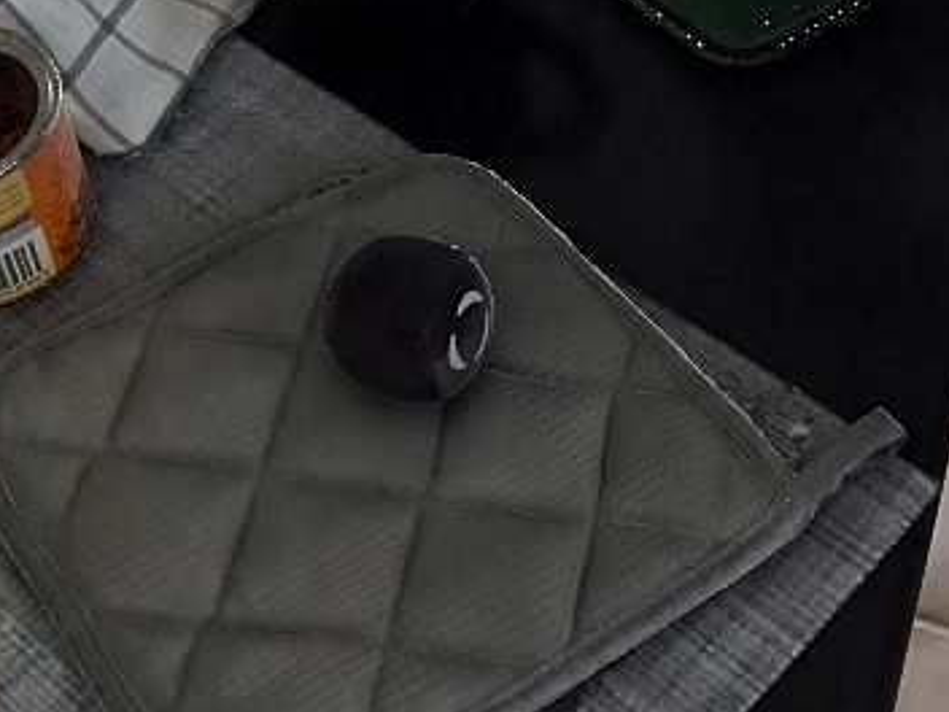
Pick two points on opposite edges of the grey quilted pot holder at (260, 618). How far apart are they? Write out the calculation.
Real size ≈ 21.6 cm
Edge pixels: (70, 655), (639, 310)
Apparent size = √((639 − 70)² + (655 − 310)²) = 665 px
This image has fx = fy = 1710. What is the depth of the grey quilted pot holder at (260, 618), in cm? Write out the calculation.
Distance = focal length × real size ÷ apparent size = 1710 × 21.6 ÷ 665 = 55.5 cm
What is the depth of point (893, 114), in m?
0.65
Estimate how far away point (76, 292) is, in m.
0.61
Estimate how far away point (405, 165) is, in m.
0.63
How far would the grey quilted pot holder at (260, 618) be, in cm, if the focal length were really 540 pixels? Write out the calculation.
Distance = focal length × real size ÷ apparent size = 540 × 21.6 ÷ 665 = 17.5 cm
